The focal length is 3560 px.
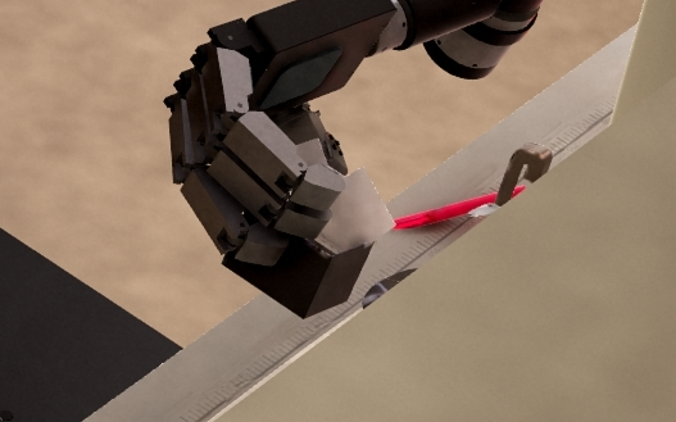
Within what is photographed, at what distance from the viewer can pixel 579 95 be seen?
3.046 m

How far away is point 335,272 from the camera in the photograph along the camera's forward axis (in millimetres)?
2500

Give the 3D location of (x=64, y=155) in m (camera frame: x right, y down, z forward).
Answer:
(-0.309, -0.062, 4.043)

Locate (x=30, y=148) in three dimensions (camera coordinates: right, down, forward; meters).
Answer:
(-0.349, -0.071, 4.043)

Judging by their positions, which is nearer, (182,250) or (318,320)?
(318,320)

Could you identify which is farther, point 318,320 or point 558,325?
point 318,320

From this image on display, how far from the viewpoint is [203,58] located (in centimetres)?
248.8

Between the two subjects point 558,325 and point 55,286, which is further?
point 55,286

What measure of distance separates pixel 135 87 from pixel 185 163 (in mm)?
1690

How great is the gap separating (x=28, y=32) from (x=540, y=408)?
319.7cm

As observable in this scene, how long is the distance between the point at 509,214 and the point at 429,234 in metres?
1.746

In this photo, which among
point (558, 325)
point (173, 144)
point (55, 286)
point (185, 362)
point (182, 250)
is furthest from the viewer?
point (182, 250)

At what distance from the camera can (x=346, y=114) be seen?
4194 millimetres

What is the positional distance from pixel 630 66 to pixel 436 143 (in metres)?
2.702

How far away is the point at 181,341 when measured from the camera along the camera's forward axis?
12.581 ft

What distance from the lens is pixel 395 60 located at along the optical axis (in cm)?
429.3

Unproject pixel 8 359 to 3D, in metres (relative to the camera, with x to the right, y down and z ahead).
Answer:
(-0.294, 0.133, 3.188)

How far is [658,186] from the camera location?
114.4 cm

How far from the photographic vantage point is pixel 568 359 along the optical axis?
107.1 centimetres

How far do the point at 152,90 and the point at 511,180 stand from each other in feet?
5.301

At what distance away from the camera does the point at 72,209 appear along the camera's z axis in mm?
3973

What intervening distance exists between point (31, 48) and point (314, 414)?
10.445 feet

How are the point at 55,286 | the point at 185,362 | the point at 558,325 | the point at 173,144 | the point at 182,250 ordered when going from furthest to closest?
1. the point at 182,250
2. the point at 55,286
3. the point at 185,362
4. the point at 173,144
5. the point at 558,325
